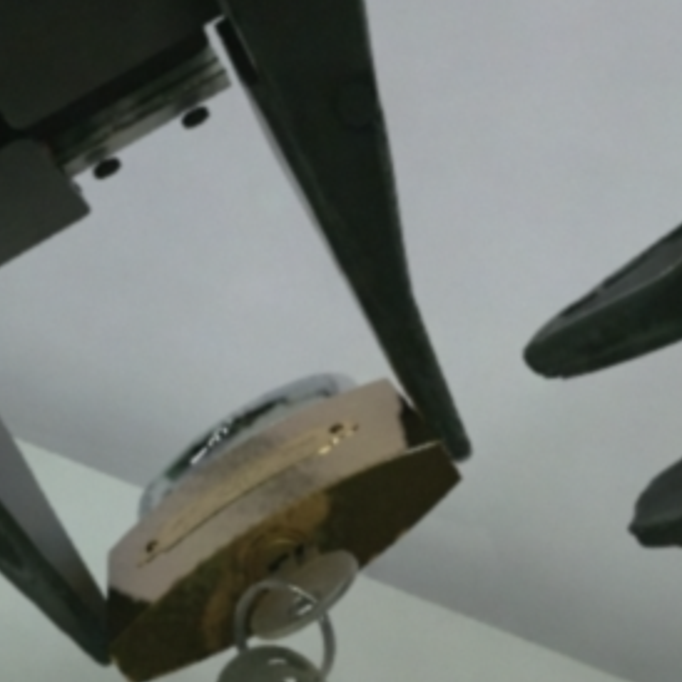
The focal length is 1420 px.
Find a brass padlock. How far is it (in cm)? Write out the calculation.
Location: (382, 469)
Endpoints: (107, 605), (420, 415)
Span in the image = √((420 − 107)² + (605 − 415)²) = 366 px
Real span ≈ 6.6 cm
Depth = focal length × real span ÷ span in the image = 1420 × 6.6 ÷ 366 = 25.6 cm
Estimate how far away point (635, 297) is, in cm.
19.7
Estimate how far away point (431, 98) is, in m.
0.828
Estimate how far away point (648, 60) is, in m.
0.778
